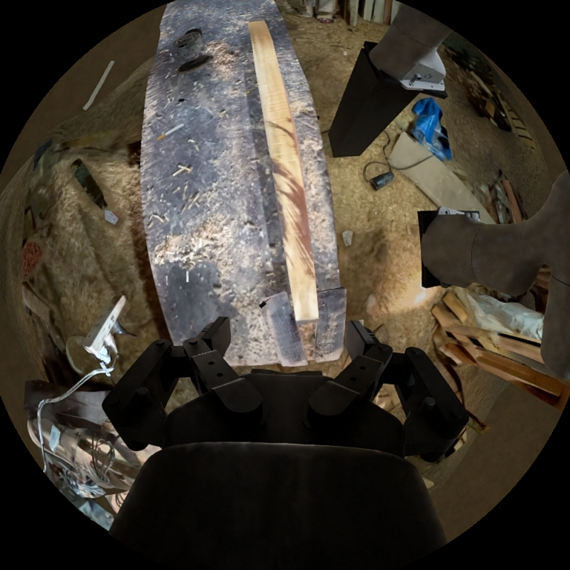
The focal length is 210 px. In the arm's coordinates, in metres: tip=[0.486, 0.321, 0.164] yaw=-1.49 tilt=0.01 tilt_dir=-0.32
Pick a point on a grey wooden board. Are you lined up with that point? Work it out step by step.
Grey wooden board: pixel (333, 300)
Where the gripper would land: (290, 276)
Error right in the picture ≈ 0.089 m
Error up in the picture ≈ -0.060 m
Picture right, in the arm's axes = (cos(yaw), sin(yaw)) = (cos(-1.49), sin(-1.49)) = (0.081, -0.997)
Picture up, in the arm's axes = (-sin(yaw), cos(yaw)) = (0.997, 0.081)
Move = error right · picture right + error up · picture up = 0.089 · (0.081, -0.997) + (-0.060) · (0.997, 0.081) = (-0.053, -0.094) m
Goal = tip + move = (0.486, 0.321) + (-0.053, -0.094) = (0.433, 0.227) m
Length of the move = √((-0.053)² + (-0.094)²) = 0.108 m
Lined up (within 0.02 m)? 0.108 ≥ 0.02, so no
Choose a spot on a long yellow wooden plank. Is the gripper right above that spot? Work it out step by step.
Long yellow wooden plank: pixel (285, 194)
Where the gripper would land: (290, 276)
Error right in the picture ≈ -0.010 m
Error up in the picture ≈ 0.134 m
Picture right, in the arm's axes = (cos(yaw), sin(yaw)) = (cos(-1.49), sin(-1.49)) = (0.081, -0.997)
Picture up, in the arm's axes = (-sin(yaw), cos(yaw)) = (0.997, 0.081)
Move = error right · picture right + error up · picture up = -0.010 · (0.081, -0.997) + 0.134 · (0.997, 0.081) = (0.133, 0.021) m
Goal = tip + move = (0.486, 0.321) + (0.133, 0.021) = (0.619, 0.342) m
Length of the move = √(0.133² + 0.021²) = 0.135 m
Lined up (within 0.02 m)? 0.135 ≥ 0.02, so no
